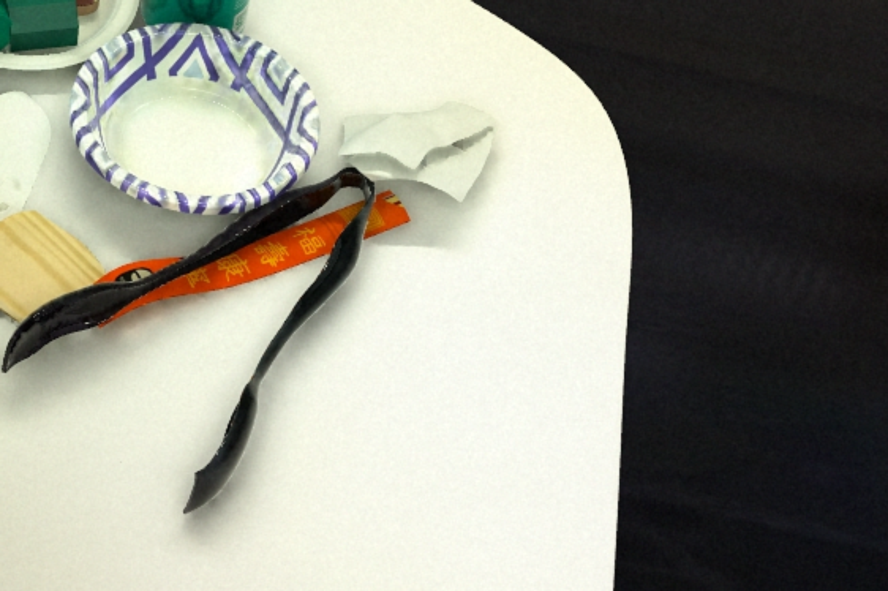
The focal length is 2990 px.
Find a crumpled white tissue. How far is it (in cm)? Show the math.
Pixel: (425, 154)
Endpoints: (344, 125), (486, 158)
Apparent size = sqrt((486 - 344)^2 + (158 - 125)^2) = 146 px
Real size ≈ 8.9 cm
Distance from the camera = focal length * real size / apparent size = 2990 * 8.9 / 146 = 182.3 cm
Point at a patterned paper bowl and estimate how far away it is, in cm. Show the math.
Pixel: (207, 109)
Endpoints: (69, 119), (318, 119)
Apparent size = 318 - 69 = 249 px
Real size ≈ 14.9 cm
Distance from the camera = focal length * real size / apparent size = 2990 * 14.9 / 249 = 178.9 cm
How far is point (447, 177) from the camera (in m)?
1.801
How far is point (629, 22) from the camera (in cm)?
303.9
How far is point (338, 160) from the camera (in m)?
1.834
